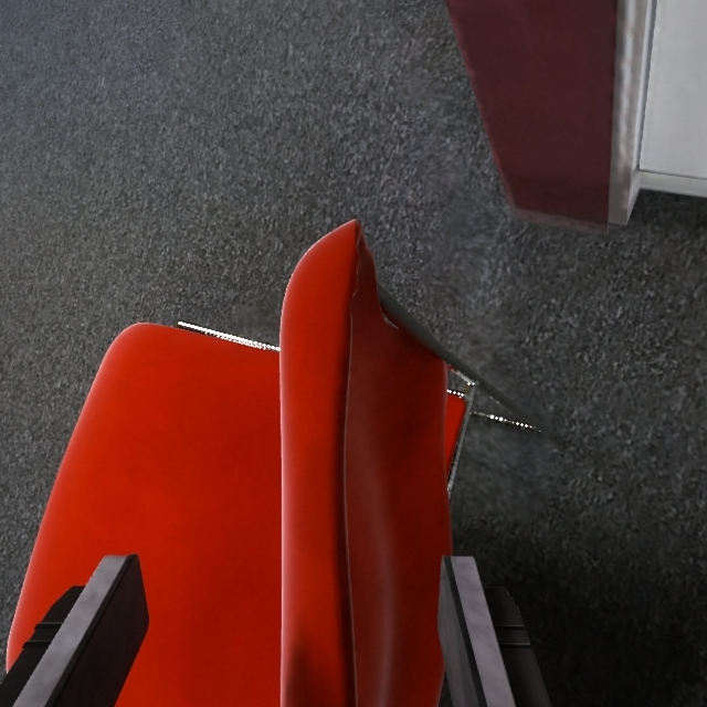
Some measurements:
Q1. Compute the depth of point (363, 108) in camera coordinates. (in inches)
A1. around 43.6 inches

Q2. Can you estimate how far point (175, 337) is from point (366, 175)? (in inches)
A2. around 25.5 inches

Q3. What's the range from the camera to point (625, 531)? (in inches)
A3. around 29.3 inches

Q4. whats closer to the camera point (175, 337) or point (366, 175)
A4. point (175, 337)

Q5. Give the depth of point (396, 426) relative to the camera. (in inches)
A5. around 13.3 inches

